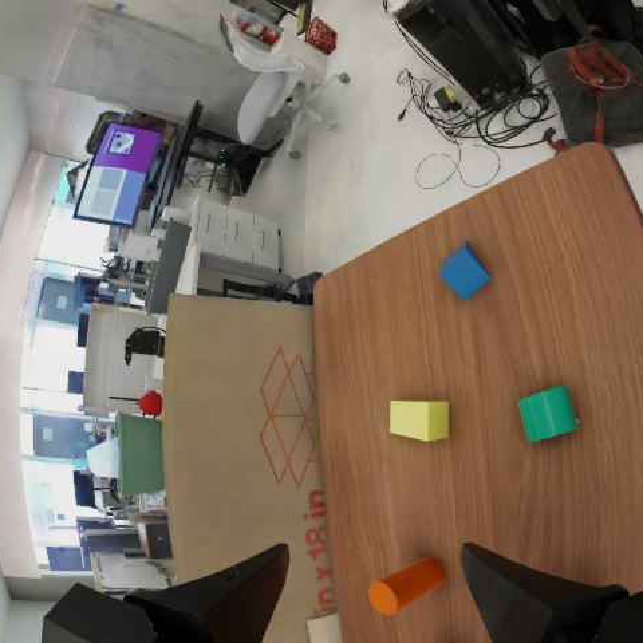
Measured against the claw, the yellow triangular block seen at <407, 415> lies right.
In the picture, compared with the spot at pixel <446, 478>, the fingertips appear lower.
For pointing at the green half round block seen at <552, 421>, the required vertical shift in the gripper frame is up.
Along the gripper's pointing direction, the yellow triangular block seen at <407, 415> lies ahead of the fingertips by 14.4 cm.
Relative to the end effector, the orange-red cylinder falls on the right.
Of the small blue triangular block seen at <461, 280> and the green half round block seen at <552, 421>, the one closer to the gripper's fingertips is the green half round block.
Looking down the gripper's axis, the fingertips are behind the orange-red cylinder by 7.2 cm.
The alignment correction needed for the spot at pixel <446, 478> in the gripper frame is 5.8 cm right and 3.0 cm down.
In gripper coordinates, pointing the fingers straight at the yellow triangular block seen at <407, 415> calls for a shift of 2.8 cm right and 1.7 cm up.
